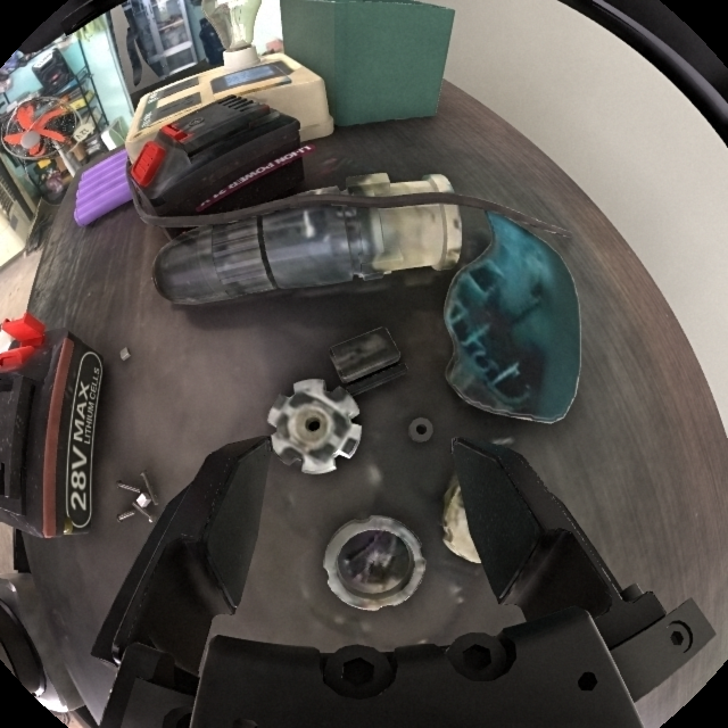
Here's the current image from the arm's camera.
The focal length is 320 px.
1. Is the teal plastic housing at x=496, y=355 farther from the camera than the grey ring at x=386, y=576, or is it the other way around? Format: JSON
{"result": "teal plastic housing"}
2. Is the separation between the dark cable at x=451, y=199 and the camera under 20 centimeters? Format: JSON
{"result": true}
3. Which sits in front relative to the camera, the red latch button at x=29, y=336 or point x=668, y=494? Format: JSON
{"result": "red latch button at x=29, y=336"}
